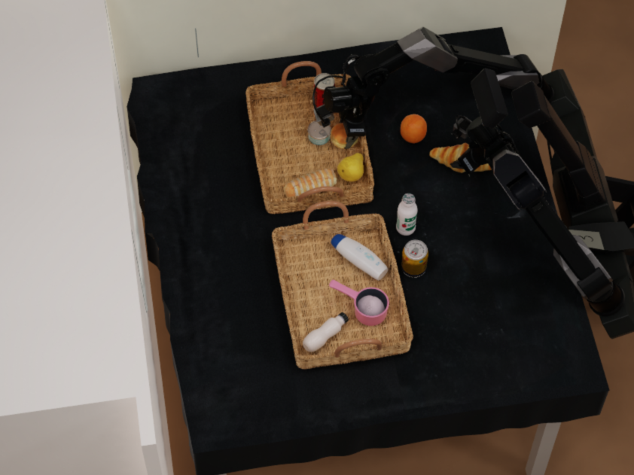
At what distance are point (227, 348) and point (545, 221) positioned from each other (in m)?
0.82

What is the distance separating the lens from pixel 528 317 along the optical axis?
12.227 feet

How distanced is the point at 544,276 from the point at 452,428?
456mm

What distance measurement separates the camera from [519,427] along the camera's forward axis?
370.4cm

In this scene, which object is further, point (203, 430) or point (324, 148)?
point (324, 148)

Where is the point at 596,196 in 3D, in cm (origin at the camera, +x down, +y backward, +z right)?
(-10.5, -385.7, 71.0)

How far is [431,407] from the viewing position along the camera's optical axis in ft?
11.79

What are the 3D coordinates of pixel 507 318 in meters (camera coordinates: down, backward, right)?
(0.199, -3.724, 0.468)

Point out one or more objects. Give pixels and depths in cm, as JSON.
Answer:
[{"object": "golden brown croissant", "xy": [441, 155], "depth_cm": 395.6}, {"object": "round orange food", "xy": [413, 131], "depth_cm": 395.7}, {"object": "white bottle", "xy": [343, 244], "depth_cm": 377.9}, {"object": "yellow fruit", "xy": [348, 165], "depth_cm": 387.8}, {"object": "yellow drink can", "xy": [412, 250], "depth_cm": 372.8}, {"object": "pink saucepan", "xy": [352, 292], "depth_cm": 368.8}]

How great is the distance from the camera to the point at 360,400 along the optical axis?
3.60m

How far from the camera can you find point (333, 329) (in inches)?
143.91

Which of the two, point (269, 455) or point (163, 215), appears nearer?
point (269, 455)

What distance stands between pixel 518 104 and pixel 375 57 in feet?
1.34

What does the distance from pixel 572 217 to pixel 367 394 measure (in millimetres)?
759

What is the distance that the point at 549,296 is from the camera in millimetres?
3759

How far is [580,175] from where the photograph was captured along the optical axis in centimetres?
380.7

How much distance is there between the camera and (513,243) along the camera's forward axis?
12.604ft

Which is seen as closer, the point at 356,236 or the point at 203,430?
the point at 203,430
